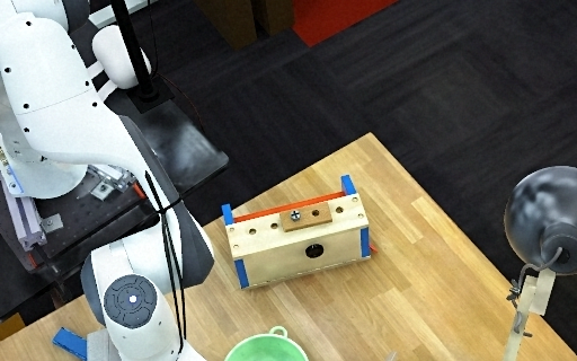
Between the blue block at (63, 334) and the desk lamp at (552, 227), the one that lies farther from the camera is the blue block.
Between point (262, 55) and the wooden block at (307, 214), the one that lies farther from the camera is point (262, 55).
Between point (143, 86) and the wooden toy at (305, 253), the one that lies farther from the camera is point (143, 86).
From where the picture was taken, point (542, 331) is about 1.62 meters away.
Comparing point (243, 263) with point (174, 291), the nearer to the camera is point (174, 291).
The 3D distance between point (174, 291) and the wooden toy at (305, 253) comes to 0.45 meters.
